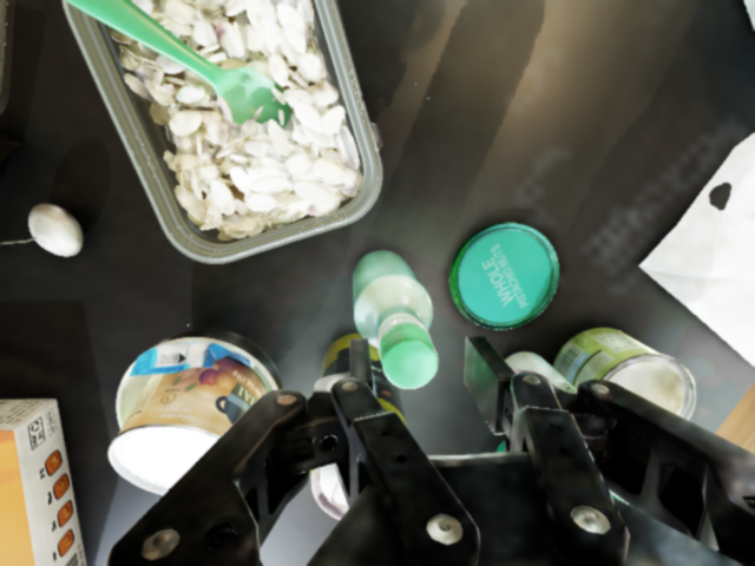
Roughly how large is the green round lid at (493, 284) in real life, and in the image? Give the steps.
Actual span ≈ 9.1 cm
Edges: (464, 314), (543, 235)
Apparent span = sqrt((543 - 464)^2 + (314 - 235)^2) = 112 px
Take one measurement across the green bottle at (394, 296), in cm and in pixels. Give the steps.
Actual span ≈ 4.3 cm
Edges: (354, 311), (423, 286)
Apparent span = sqrt((423 - 354)^2 + (311 - 286)^2) = 73 px
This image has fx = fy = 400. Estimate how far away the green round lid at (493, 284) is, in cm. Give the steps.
Distance = focal length * actual span / apparent span = 400 * 9.1 / 112 = 32.5 cm
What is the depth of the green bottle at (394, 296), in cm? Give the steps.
Distance = focal length * actual span / apparent span = 400 * 4.3 / 73 = 23.6 cm
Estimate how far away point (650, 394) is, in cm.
31.0
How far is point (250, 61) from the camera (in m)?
0.26
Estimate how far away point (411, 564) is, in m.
0.07
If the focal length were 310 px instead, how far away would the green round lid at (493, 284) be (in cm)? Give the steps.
Distance = focal length * actual span / apparent span = 310 * 9.1 / 112 = 25.2 cm
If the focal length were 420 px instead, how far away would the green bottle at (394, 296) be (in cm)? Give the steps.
Distance = focal length * actual span / apparent span = 420 * 4.3 / 73 = 24.7 cm
